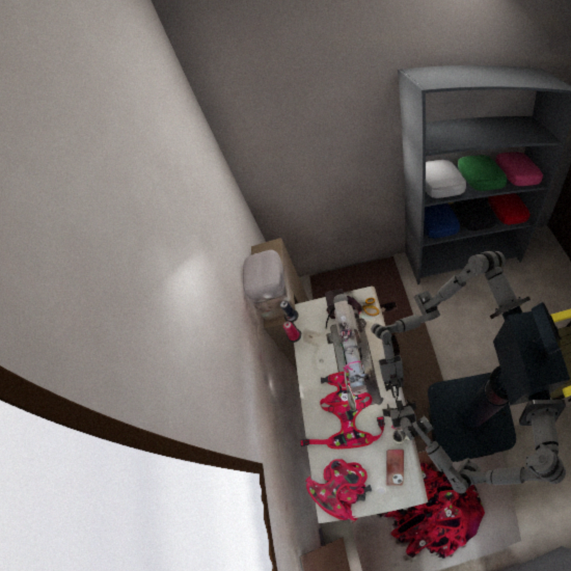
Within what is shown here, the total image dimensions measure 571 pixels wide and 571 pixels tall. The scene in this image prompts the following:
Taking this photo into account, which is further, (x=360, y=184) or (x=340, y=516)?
(x=360, y=184)

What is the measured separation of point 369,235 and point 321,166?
2.637 ft

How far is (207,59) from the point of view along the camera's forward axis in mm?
1449

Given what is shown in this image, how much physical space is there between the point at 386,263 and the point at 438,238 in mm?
666

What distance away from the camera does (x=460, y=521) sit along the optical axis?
139.6 centimetres

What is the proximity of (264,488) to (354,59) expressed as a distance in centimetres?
208.9

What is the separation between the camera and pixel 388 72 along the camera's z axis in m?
1.54

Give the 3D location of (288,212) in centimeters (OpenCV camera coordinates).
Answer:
(1.2, -54.3, 238.3)

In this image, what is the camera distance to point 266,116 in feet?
5.81

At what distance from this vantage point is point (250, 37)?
1.38m

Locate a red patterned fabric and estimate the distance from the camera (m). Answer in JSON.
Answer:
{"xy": [442, 493], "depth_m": 1.506}

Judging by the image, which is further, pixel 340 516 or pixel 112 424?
pixel 340 516

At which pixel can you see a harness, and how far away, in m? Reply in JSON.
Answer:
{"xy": [342, 476], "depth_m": 1.264}

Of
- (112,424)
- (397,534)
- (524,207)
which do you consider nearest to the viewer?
(112,424)

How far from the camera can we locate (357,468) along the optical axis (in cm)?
126.8

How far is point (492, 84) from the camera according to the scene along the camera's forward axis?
48.41 inches

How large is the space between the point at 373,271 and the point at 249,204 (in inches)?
48.35

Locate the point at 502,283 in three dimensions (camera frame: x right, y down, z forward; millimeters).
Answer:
(794, -25, 1012)

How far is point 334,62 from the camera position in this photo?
1509 mm
